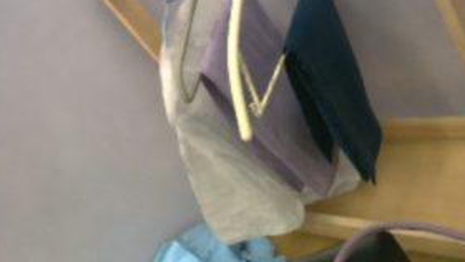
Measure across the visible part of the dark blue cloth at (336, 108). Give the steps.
Physical span ≈ 29.7 cm
Edge pixels: (297, 3), (364, 180)
Apparent span = sqrt((364 - 297)^2 + (180 - 3)^2) = 189 px
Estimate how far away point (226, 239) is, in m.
0.788
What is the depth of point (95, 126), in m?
0.847
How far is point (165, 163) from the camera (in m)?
0.942
